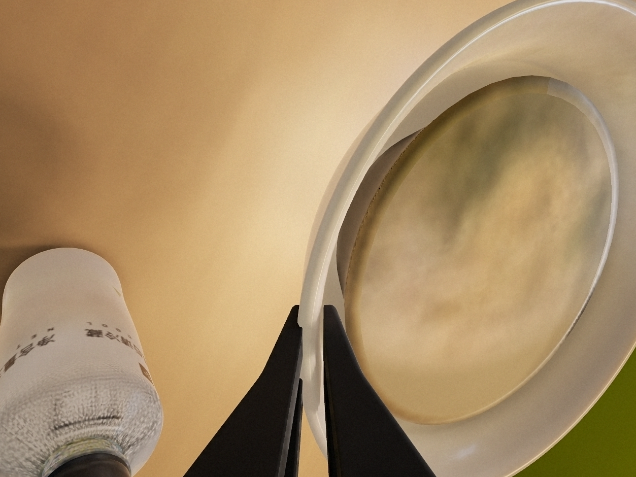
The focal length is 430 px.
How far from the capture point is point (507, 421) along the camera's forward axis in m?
0.208

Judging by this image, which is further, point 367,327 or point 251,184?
point 251,184

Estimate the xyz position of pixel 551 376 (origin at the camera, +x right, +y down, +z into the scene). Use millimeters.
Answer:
(119, 70, 218)

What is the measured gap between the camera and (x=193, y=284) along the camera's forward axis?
338 millimetres

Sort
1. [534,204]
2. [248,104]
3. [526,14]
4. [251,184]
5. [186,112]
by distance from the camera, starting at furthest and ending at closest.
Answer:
1. [251,184]
2. [248,104]
3. [186,112]
4. [534,204]
5. [526,14]

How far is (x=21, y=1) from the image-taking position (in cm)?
23.4

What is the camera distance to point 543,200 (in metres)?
0.177

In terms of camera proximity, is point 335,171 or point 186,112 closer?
point 335,171

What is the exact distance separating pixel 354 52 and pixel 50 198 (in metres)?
0.246

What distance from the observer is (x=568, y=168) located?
0.584ft

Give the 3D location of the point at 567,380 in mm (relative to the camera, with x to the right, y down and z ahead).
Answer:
(125, 71, 215)

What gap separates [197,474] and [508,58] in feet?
0.523

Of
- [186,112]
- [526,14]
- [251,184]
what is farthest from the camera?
[251,184]

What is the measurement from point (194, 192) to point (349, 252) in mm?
196

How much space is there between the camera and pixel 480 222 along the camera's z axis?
0.164 m

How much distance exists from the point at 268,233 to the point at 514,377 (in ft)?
0.706

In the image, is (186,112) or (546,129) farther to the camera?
(186,112)

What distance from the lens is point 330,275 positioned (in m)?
0.192

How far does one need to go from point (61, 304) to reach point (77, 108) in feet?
0.412

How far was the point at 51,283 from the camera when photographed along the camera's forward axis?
0.230m

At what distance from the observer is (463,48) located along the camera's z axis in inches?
4.39

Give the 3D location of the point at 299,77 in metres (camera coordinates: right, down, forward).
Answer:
(-0.014, -0.124, 0.329)

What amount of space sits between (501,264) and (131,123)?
0.238 metres
